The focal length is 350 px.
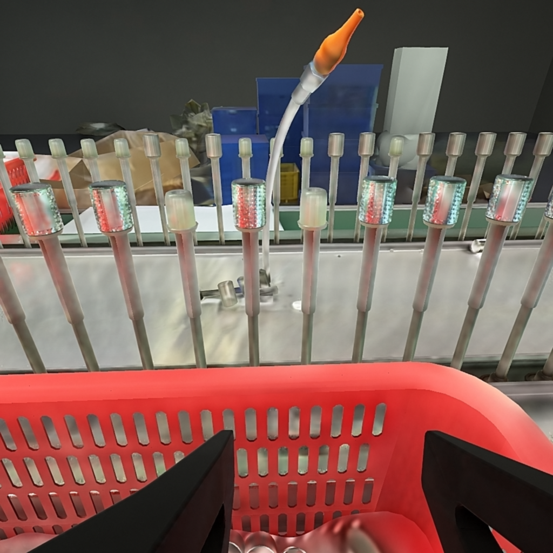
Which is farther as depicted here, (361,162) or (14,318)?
(361,162)

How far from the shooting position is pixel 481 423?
0.656 ft

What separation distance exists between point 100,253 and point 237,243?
0.252 m

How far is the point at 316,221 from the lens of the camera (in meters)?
0.270

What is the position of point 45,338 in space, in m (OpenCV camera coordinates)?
(-0.282, 0.076, 0.431)

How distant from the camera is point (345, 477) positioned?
0.246 m

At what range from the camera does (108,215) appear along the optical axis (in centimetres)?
25.5

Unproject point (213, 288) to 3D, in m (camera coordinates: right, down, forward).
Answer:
(-0.097, 0.018, 0.542)

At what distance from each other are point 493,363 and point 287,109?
0.350m

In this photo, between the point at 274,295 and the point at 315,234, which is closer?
the point at 315,234

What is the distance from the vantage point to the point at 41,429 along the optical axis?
215 millimetres

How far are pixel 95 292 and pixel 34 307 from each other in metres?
0.078

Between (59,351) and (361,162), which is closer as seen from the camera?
(59,351)

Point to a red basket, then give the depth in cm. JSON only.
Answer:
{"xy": [264, 388], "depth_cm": 21.0}

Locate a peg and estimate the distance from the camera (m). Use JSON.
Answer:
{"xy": [179, 206], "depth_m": 0.259}

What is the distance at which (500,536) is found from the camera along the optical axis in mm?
186

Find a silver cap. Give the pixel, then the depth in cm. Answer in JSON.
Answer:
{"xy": [30, 195], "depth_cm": 24.2}

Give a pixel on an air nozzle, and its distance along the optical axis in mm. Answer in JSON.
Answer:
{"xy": [331, 46], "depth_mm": 256}

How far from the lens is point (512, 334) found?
0.343 meters

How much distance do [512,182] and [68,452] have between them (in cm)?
36.3

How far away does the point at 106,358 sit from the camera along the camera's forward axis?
1.306 ft
